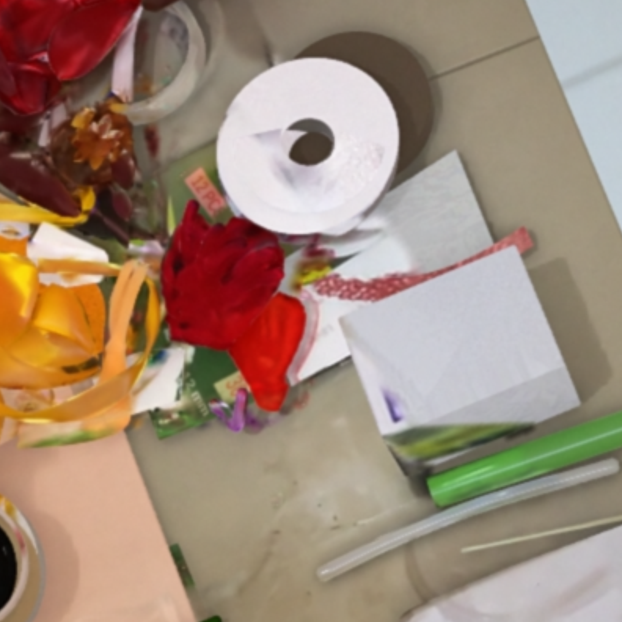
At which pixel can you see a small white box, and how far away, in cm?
(479,365), 180.4 cm

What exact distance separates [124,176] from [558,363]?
30.9 cm

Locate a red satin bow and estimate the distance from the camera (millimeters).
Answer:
(24,18), 1966 millimeters

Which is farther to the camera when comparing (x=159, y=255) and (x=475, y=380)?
(x=159, y=255)

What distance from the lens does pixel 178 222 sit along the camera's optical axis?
6.379 ft

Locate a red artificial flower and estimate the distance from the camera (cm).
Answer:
(223, 303), 187.6 cm

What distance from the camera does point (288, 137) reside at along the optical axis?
6.306ft

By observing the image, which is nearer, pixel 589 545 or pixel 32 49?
pixel 589 545

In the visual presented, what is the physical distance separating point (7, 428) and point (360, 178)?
263mm

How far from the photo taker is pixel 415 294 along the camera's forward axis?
5.996ft

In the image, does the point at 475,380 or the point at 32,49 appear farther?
the point at 32,49

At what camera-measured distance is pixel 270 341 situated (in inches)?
73.92

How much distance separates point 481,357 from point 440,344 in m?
0.025

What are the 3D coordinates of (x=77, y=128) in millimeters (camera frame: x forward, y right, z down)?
(1948, -144, -113)

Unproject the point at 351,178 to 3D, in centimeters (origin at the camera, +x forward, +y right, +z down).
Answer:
(189.0, 2.4, -8.0)

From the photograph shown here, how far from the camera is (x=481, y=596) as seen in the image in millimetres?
1810

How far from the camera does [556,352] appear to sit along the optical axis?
1798 millimetres

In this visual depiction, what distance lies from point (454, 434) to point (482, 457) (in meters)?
0.025

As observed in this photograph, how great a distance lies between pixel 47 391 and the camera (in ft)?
6.298

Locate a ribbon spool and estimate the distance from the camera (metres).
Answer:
[352, 171], 1.891 metres

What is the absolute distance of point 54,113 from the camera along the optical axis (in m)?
1.962
